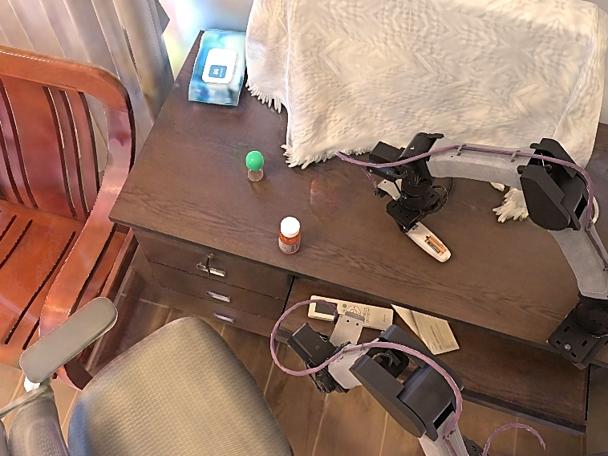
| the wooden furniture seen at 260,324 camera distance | 1.81 m |
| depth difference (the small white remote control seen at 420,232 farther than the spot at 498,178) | 0.30 m |
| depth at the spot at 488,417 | 1.88 m |
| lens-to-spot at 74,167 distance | 1.63 m |
